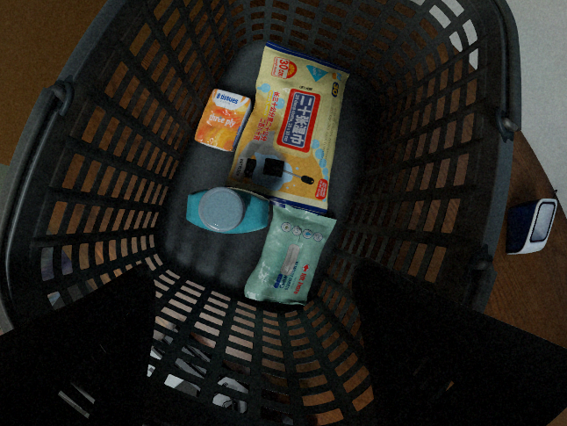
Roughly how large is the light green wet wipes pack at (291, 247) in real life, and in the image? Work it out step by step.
Real size ≈ 12.5 cm
Opposite edges: (273, 302), (305, 210)
Size in the image = √((305 − 273)² + (302 − 210)²) = 97 px
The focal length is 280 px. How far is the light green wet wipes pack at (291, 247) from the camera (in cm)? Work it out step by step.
Distance = focal length × real size / size in the image = 280 × 12.5 / 97 = 36.1 cm
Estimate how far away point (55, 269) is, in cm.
16.4
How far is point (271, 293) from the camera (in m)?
0.336
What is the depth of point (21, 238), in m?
0.129
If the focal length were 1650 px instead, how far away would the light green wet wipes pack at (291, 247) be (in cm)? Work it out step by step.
Distance = focal length × real size / size in the image = 1650 × 12.5 / 97 = 212.6 cm
